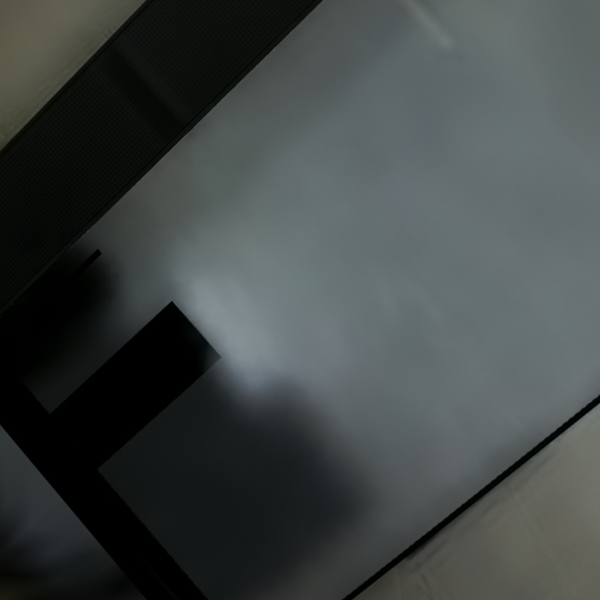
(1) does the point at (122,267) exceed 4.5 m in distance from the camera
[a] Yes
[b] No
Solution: [b] No
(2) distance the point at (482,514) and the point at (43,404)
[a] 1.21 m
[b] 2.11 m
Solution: [a] 1.21 m
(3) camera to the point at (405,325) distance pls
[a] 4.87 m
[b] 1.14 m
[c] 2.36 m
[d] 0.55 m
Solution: [c] 2.36 m
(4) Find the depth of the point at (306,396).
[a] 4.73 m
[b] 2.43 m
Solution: [b] 2.43 m
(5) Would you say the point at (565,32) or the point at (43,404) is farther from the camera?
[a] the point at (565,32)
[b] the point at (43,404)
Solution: [b] the point at (43,404)
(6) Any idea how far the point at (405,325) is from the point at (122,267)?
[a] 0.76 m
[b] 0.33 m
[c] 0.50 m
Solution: [a] 0.76 m
